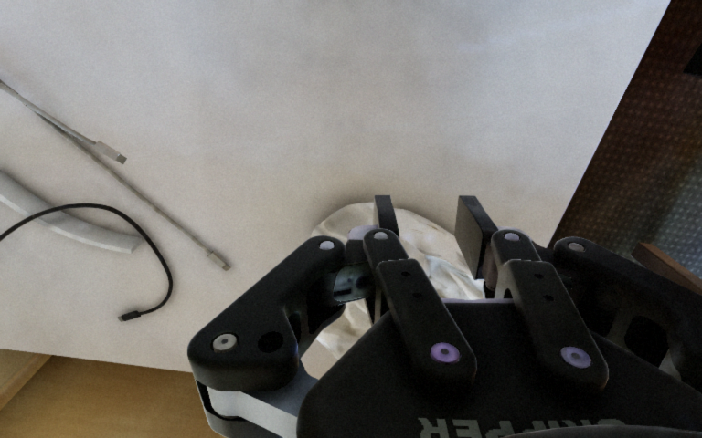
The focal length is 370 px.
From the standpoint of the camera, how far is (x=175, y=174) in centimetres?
36.2

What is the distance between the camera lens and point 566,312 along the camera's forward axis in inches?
3.29

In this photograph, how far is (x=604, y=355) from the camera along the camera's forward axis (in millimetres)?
81

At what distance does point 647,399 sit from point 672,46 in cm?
136.1

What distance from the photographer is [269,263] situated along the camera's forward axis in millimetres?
410

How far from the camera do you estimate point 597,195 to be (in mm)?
1229

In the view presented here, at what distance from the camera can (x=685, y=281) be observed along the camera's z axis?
1.124 metres

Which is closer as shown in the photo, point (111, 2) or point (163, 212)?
point (111, 2)

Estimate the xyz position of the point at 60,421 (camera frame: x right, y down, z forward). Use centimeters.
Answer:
(-38.6, 27.0, 48.9)

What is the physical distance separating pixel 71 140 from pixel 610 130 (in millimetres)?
1331

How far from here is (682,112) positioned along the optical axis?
3.609ft

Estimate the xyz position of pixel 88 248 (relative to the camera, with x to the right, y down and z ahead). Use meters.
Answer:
(-0.288, 0.033, 0.403)

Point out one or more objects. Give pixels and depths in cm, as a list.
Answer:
- black cable (7, 232): 35.3 cm
- short cable (108, 151): 34.4 cm

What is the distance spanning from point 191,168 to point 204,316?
0.191 meters

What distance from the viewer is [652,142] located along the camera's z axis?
114.3 cm

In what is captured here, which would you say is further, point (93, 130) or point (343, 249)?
point (93, 130)

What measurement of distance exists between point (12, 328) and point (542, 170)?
2.119ft

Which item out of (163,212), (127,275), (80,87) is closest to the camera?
(80,87)
